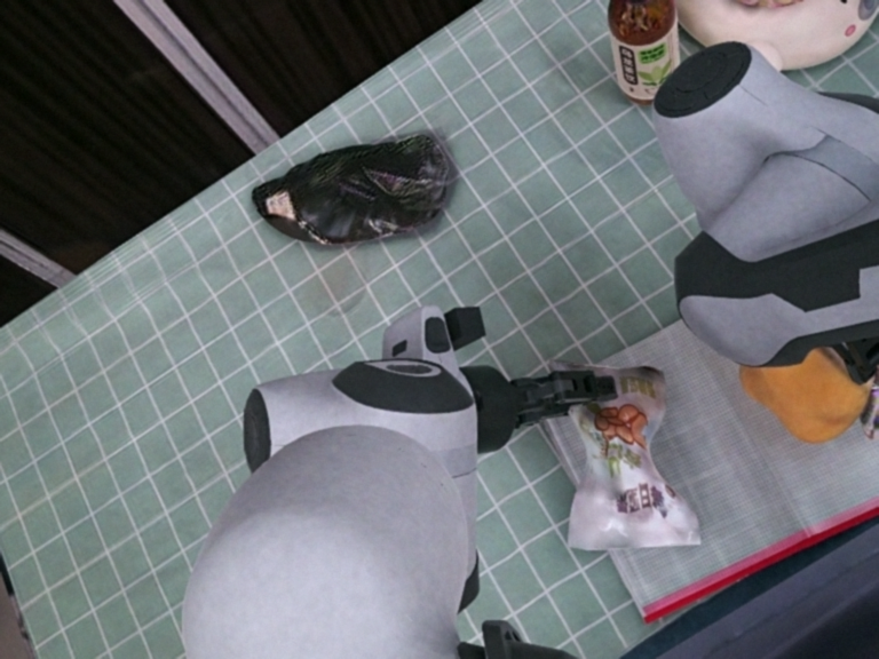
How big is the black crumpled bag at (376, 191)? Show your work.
Real size ~ 23.1 cm
Endpoints: (259, 214), (461, 175)
Apparent size = sqrt((461 - 259)**2 + (214 - 175)**2) = 206 px
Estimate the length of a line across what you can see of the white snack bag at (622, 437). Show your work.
Real size ~ 16.5 cm
Endpoints: (615, 367), (635, 547)
Apparent size = sqrt((635 - 615)**2 + (547 - 367)**2) = 181 px
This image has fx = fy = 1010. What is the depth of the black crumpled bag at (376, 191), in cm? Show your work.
Distance = focal length * real size / apparent size = 1010 * 23.1 / 206 = 113.3 cm
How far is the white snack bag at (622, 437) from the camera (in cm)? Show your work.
Distance = focal length * real size / apparent size = 1010 * 16.5 / 181 = 92.1 cm
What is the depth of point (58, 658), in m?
1.08
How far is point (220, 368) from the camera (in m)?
1.12
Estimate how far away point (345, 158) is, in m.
1.12
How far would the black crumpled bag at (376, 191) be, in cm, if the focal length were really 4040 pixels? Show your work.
Distance = focal length * real size / apparent size = 4040 * 23.1 / 206 = 453.0 cm
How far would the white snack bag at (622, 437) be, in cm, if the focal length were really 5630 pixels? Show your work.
Distance = focal length * real size / apparent size = 5630 * 16.5 / 181 = 513.2 cm
